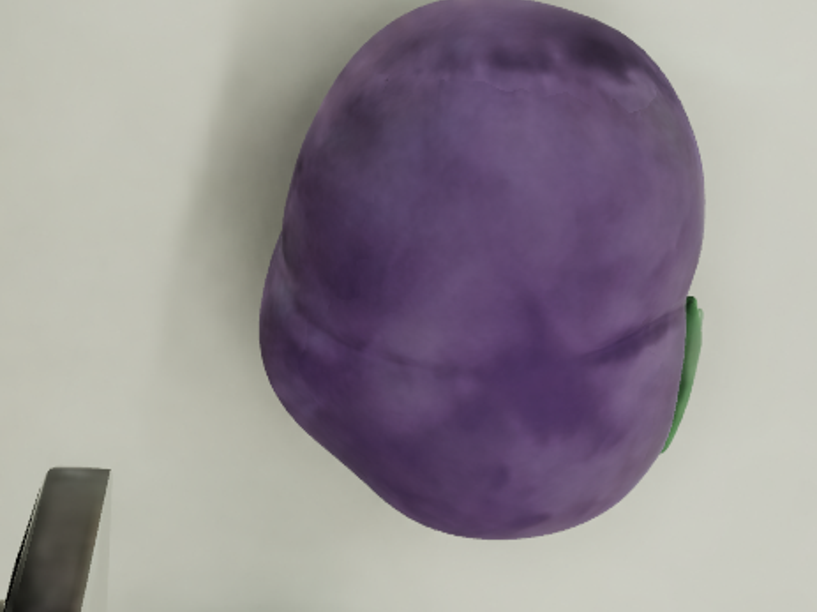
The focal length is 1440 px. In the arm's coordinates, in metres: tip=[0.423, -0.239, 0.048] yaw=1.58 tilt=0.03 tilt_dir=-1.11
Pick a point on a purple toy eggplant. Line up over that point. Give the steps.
Purple toy eggplant: pixel (475, 166)
Spot straight below the gripper: (435, 391)
Error right in the picture ≈ 0.002 m
Error up in the picture ≈ 0.035 m
Picture right, in the arm's axes = (cos(yaw), sin(yaw)) = (cos(1.58), sin(1.58)) = (-0.009, 1.000)
Picture up, in the arm's axes = (-sin(yaw), cos(yaw)) = (-1.000, -0.009)
Move = error right * picture right + error up * picture up = 0.002 * (-0.009, 1.000) + 0.035 * (-1.000, -0.009) = (-0.035, 0.002) m
Goal = tip + move = (0.423, -0.239) + (-0.035, 0.002) = (0.388, -0.237) m
Length of the move = sqrt((-0.035)^2 + 0.002^2) = 0.035 m
Lined up before moving (within 0.02 m)? 0.035 >= 0.02, so no
